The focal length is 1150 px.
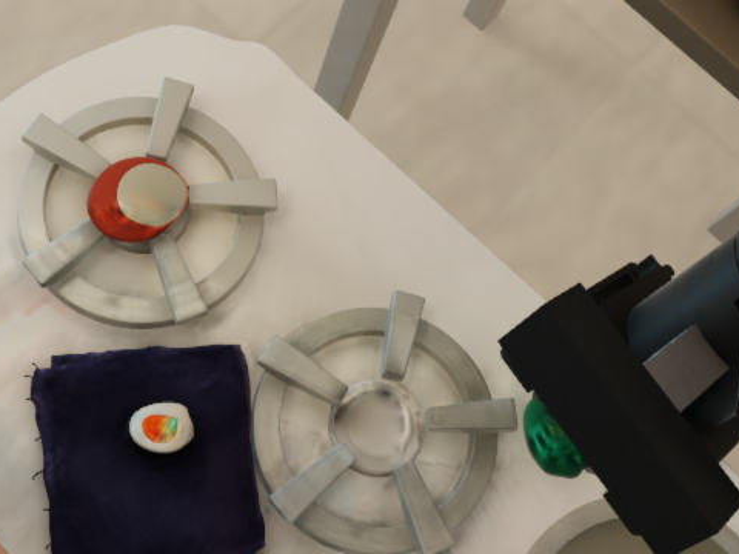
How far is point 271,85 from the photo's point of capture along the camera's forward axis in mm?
656

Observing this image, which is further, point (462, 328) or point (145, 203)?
point (462, 328)

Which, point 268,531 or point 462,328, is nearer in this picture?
point 268,531

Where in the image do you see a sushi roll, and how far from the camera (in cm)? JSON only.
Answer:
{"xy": [171, 440], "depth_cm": 54.8}

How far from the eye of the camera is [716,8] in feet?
1.996

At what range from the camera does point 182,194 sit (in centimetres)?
59.3

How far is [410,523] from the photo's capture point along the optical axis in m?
0.574

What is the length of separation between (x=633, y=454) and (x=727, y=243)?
10.0 cm

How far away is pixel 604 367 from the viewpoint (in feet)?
1.242

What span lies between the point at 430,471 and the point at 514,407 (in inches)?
2.19

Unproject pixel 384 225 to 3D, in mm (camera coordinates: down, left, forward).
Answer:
(-29, -8, 643)

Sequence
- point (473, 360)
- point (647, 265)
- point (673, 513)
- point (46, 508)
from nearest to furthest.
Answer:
point (673, 513)
point (647, 265)
point (46, 508)
point (473, 360)

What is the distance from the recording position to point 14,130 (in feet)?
2.024

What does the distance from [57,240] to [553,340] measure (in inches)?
11.67

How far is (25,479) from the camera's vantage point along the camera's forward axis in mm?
561

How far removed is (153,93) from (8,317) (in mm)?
150

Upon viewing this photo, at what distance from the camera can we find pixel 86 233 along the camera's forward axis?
58.2 centimetres

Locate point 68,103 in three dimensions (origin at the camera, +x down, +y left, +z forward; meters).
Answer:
(-0.095, 0.166, 0.628)
